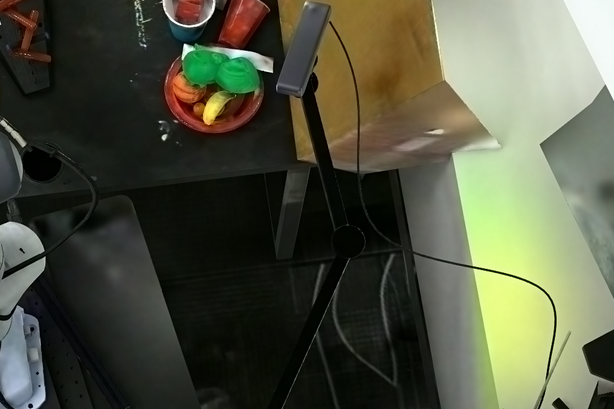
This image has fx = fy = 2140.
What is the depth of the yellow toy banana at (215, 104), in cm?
393.3
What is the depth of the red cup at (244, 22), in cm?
421.3
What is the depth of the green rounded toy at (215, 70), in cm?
393.2
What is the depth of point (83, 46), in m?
4.06
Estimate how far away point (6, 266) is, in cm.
329.1
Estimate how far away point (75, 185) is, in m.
3.97
